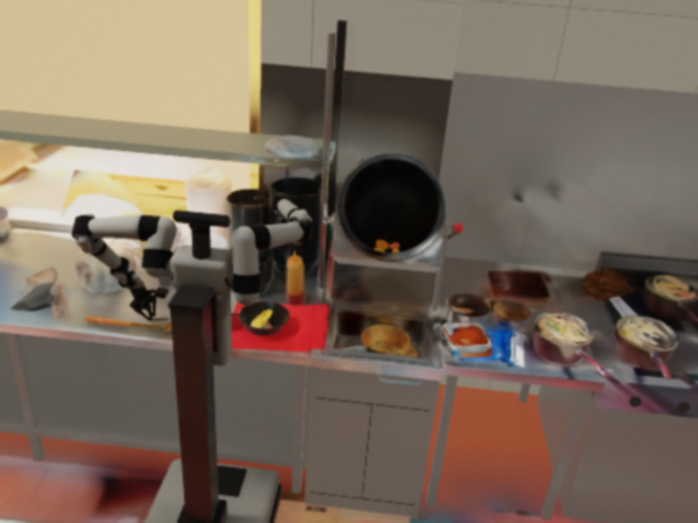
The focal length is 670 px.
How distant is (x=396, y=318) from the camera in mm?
2845

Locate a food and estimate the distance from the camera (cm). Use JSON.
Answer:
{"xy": [648, 335], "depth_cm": 262.8}

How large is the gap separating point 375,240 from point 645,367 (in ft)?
3.88

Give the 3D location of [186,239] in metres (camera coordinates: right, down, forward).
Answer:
(-0.720, -0.099, 2.955)

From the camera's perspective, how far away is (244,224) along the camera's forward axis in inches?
116.25

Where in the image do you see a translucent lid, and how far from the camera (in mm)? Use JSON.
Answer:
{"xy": [286, 142], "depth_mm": 2772}

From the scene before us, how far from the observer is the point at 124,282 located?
2481 mm

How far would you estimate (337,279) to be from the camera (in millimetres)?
3072

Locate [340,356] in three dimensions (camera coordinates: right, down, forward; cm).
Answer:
(-3.4, 35.9, 253.5)

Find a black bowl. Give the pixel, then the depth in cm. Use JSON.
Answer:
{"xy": [284, 315], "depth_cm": 270.7}

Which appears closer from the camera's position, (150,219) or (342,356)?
(150,219)

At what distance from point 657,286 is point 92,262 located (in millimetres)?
2467

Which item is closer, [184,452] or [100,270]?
[184,452]

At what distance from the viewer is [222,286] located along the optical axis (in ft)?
7.10

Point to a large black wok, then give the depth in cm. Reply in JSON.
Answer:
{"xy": [413, 218], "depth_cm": 285.5}

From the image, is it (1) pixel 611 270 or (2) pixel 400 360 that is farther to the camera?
(1) pixel 611 270

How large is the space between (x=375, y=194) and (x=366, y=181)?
8.9 cm

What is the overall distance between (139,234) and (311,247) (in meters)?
0.98

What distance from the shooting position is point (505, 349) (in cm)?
263.4

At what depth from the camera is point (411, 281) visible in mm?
3105

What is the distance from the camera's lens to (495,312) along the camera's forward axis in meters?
2.79
